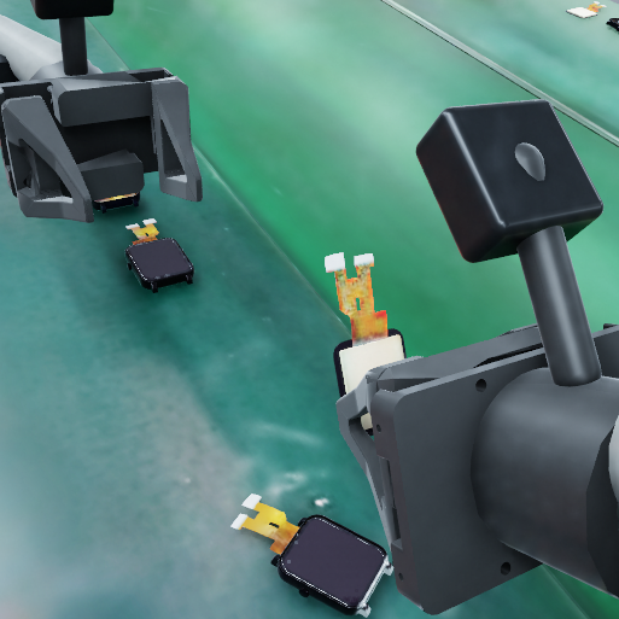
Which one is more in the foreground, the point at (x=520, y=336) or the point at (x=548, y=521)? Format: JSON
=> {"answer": "point at (x=548, y=521)"}
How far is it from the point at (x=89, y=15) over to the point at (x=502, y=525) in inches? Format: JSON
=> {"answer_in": 14.1}
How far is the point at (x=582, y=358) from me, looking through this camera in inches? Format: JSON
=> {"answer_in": 8.1}
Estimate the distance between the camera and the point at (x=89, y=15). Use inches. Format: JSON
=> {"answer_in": 16.9}
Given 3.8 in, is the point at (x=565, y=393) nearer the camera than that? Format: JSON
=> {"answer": false}
